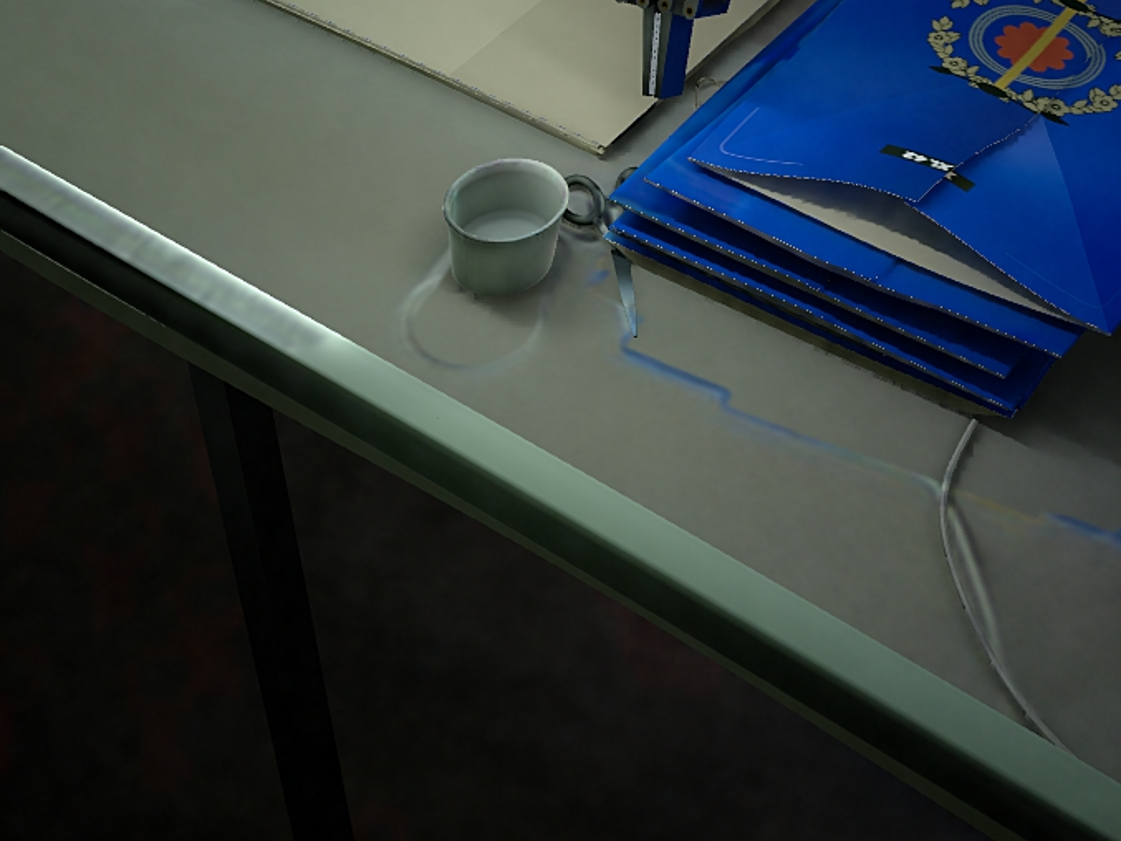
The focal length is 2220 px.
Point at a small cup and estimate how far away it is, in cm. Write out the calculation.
Location: (502, 237)
Edge pixels: (505, 158), (505, 294)
Apparent size = 294 - 158 = 136 px
Actual size: about 8.8 cm
Depth = focal length * actual size / apparent size = 2220 * 8.8 / 136 = 143.6 cm
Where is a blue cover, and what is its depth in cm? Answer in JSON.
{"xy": [1022, 179], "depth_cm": 134.6}
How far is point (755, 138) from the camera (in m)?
1.385
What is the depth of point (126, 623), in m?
2.140
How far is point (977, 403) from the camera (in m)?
1.307
